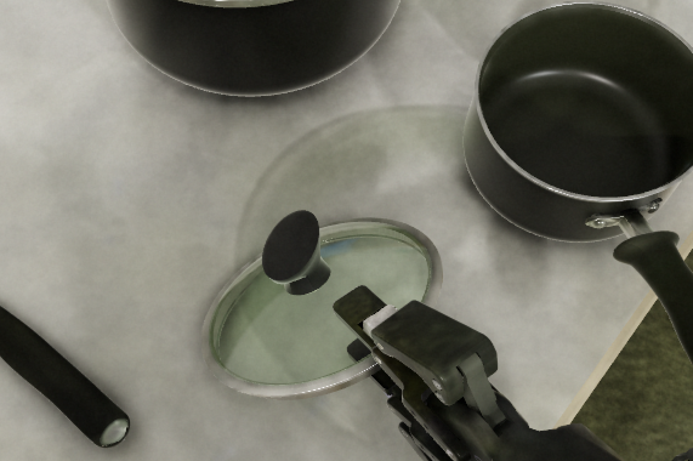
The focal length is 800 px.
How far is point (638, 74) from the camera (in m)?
0.551
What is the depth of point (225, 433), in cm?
49.5
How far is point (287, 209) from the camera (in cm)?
54.9
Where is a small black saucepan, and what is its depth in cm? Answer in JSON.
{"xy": [575, 109], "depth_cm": 56.9}
